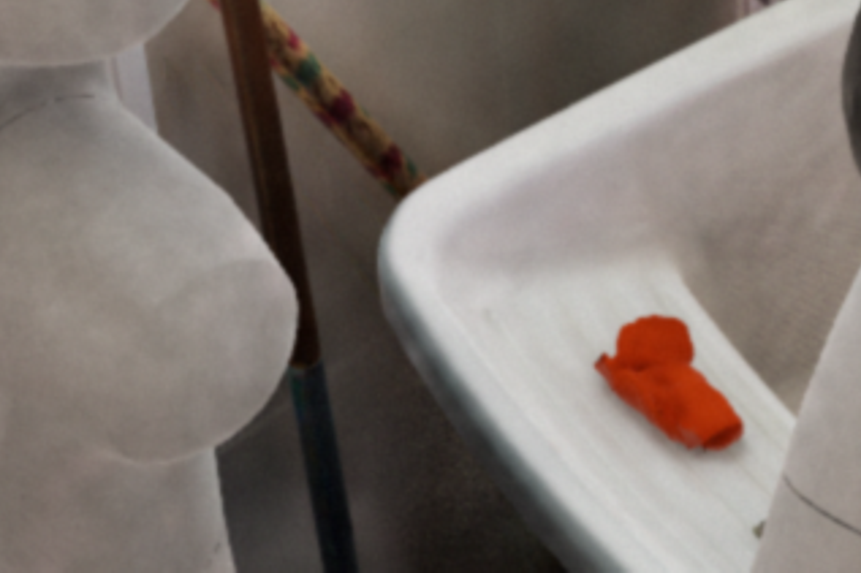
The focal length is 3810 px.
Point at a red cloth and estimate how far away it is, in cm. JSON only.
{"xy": [683, 411], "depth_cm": 193.6}
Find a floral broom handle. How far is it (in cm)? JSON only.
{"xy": [281, 52], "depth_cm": 211.4}
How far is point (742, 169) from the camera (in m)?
2.093
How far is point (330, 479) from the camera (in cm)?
225.6
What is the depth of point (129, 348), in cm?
141.0
